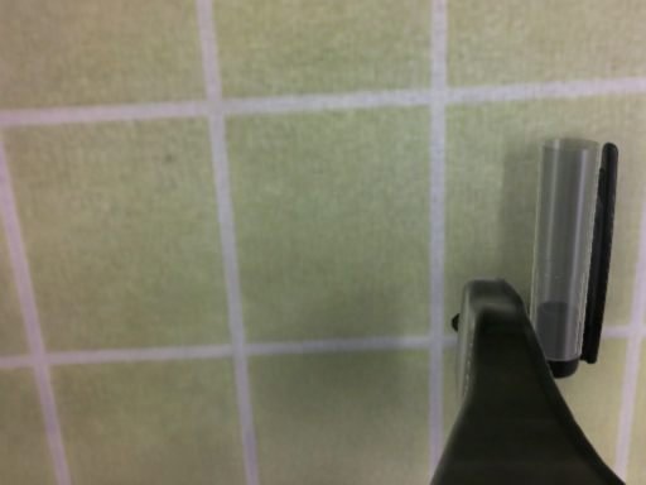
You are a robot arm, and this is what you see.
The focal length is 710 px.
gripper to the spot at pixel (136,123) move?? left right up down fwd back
7.6 centimeters to the left, then 2.6 centimeters up, then 2.3 centimeters forward
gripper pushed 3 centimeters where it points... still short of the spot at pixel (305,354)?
nope
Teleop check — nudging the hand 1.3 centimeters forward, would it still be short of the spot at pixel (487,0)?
yep
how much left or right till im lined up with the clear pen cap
0.2 centimeters to the left
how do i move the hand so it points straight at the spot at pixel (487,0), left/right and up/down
1.6 centimeters to the left, then 4.6 centimeters up
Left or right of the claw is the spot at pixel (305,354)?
left
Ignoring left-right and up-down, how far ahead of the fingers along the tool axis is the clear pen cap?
0.8 centimeters
